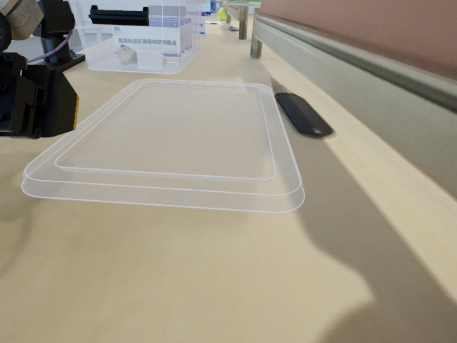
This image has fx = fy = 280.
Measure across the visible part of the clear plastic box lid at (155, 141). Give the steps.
Physical span ≈ 28.7 cm
Opposite edges: (64, 135), (292, 150)
Apparent span = √((292 − 64)² + (150 − 135)²) = 228 px
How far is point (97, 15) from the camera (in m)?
0.618
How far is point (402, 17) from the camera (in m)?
0.228
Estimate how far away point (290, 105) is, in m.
0.518
